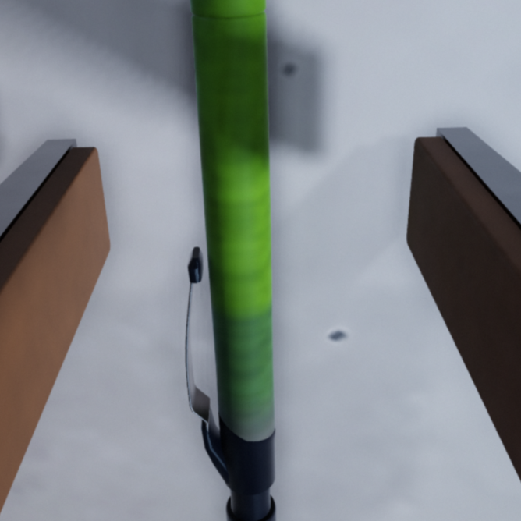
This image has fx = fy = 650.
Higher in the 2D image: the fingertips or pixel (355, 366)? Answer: the fingertips
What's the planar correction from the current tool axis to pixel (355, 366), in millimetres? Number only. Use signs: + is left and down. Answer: [-18, 38]
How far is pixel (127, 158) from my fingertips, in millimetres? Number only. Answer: 23
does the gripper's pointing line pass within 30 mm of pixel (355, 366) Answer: no
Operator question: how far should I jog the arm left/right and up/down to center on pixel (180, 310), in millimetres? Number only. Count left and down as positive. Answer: [12, 26]
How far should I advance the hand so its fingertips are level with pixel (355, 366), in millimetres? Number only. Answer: 12
